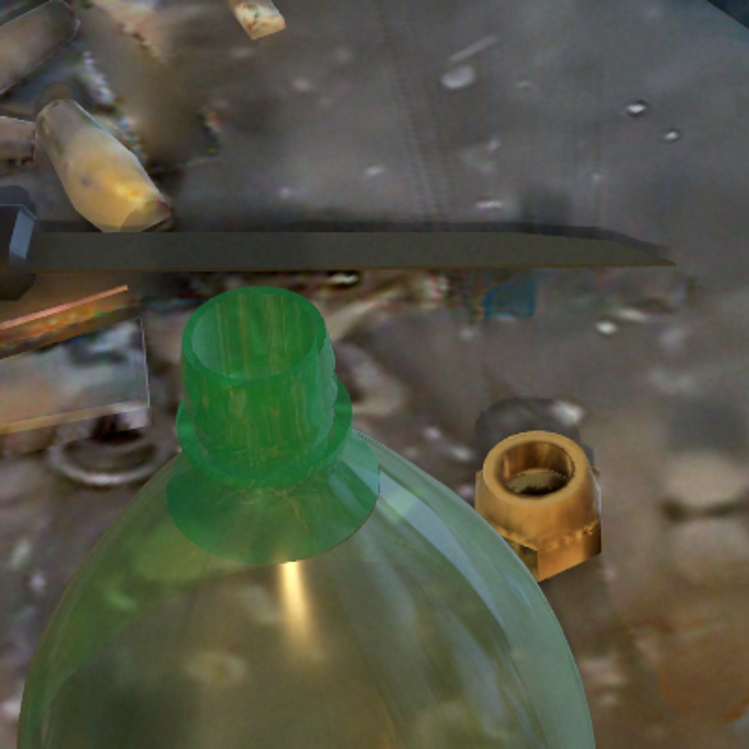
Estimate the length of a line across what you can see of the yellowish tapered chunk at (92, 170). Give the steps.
True span ≈ 1.6 cm
Opposite edges: (65, 188), (127, 148)
Apparent span = √((127 - 65)² + (188 - 148)²) = 74 px
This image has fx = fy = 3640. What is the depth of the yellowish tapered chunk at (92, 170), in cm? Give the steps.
Depth = focal length · true span / apparent span = 3640 · 1.6 / 74 = 78.7 cm
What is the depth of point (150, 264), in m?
0.786
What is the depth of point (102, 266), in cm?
78.6
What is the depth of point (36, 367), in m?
0.762
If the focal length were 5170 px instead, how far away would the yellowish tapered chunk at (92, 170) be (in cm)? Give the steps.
Depth = focal length · true span / apparent span = 5170 · 1.6 / 74 = 111.8 cm
